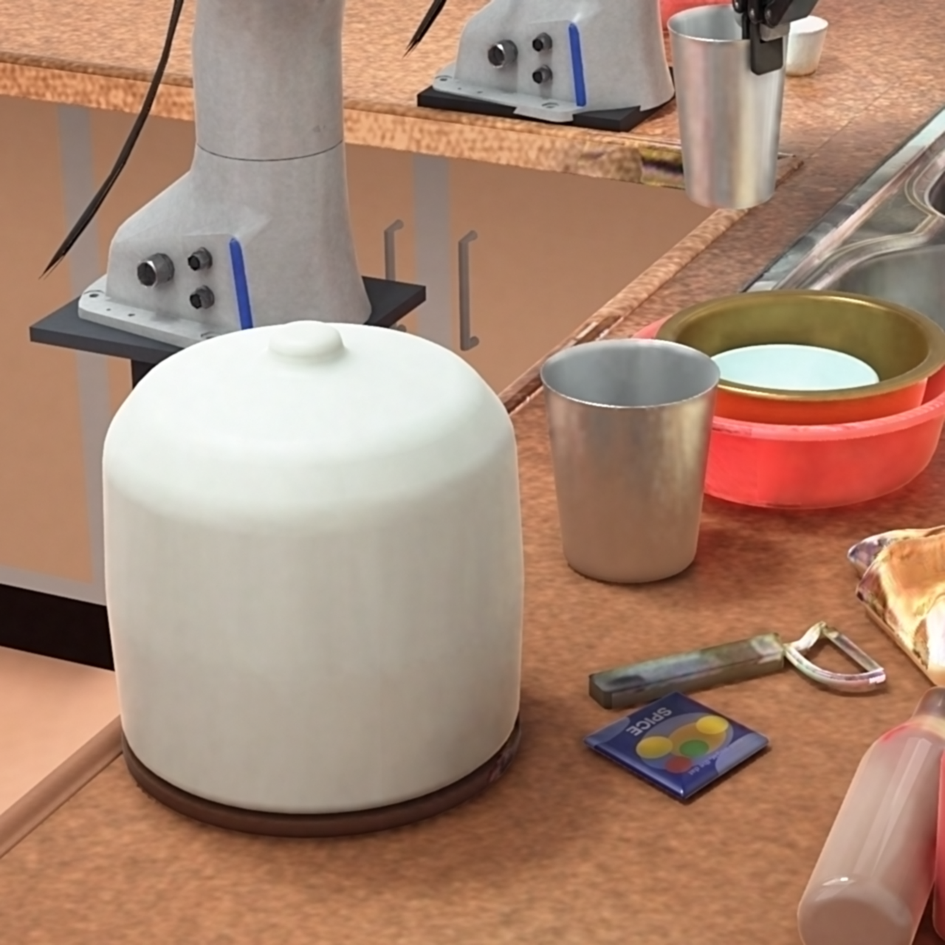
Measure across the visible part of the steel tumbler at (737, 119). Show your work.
Actual span ~ 13.6 cm
Edge pixels: (725, 4), (747, 207)
Apparent span = sqrt((747 - 725)**2 + (207 - 4)**2) = 204 px
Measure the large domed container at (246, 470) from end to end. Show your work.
Actual span ~ 27.7 cm
Edge pixels: (306, 321), (323, 837)
Apparent span = sqrt((323 - 306)**2 + (837 - 321)**2) = 516 px
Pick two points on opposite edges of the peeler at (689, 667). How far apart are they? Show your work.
Actual span ~ 16.7 cm
Edge pixels: (588, 677), (862, 651)
Apparent span = sqrt((862 - 588)**2 + (677 - 651)**2) = 275 px
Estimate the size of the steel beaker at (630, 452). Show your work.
Actual span ~ 15.9 cm
Edge pixels: (630, 339), (630, 582)
Apparent span = 582 - 339 = 243 px
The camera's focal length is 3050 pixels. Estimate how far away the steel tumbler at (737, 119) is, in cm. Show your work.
Distance from the camera = focal length * actual span / apparent span = 3050 * 13.6 / 204 = 203.3 cm
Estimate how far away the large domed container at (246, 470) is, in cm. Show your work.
Distance from the camera = focal length * actual span / apparent span = 3050 * 27.7 / 516 = 163.7 cm
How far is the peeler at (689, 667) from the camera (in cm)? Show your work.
Distance from the camera = focal length * actual span / apparent span = 3050 * 16.7 / 275 = 185.2 cm
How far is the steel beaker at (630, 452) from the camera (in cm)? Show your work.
Distance from the camera = focal length * actual span / apparent span = 3050 * 15.9 / 243 = 199.6 cm
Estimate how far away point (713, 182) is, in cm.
198.9
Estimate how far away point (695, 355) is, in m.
1.93
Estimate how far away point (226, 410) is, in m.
1.60
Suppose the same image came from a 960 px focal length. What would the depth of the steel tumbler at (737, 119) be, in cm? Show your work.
Distance from the camera = focal length * actual span / apparent span = 960 * 13.6 / 204 = 64.0 cm
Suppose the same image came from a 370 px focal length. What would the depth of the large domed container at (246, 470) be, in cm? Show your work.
Distance from the camera = focal length * actual span / apparent span = 370 * 27.7 / 516 = 19.9 cm
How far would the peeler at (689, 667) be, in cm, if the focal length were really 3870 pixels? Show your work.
Distance from the camera = focal length * actual span / apparent span = 3870 * 16.7 / 275 = 235.0 cm
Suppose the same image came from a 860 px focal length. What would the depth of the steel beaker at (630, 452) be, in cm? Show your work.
Distance from the camera = focal length * actual span / apparent span = 860 * 15.9 / 243 = 56.3 cm
